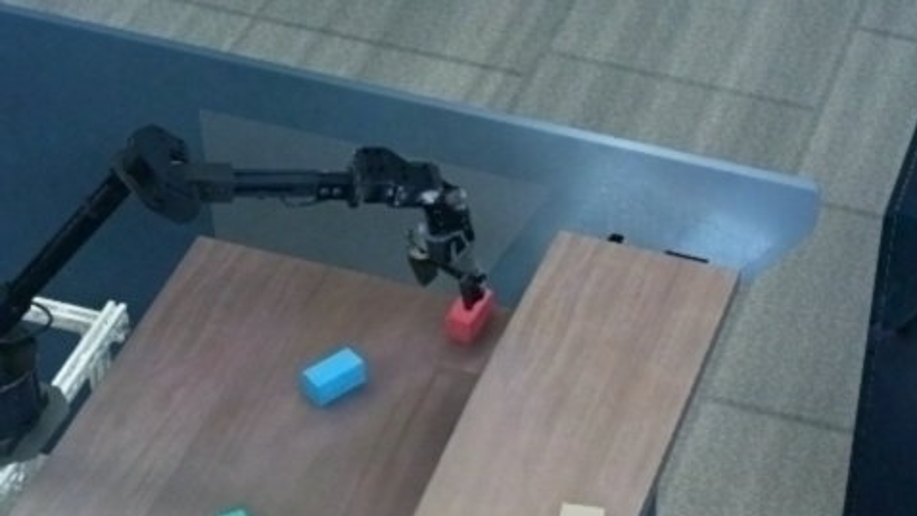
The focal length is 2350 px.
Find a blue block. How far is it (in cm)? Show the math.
Location: (338, 378)
Endpoints: (305, 392), (363, 360)
Size in the image = √((363 - 305)² + (392 - 360)²) = 66 px
True size ≈ 6.9 cm
Depth = focal length · true size / size in the image = 2350 · 6.9 / 66 = 245.7 cm
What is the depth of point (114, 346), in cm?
310.4
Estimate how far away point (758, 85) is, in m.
4.071
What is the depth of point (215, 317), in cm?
253.4
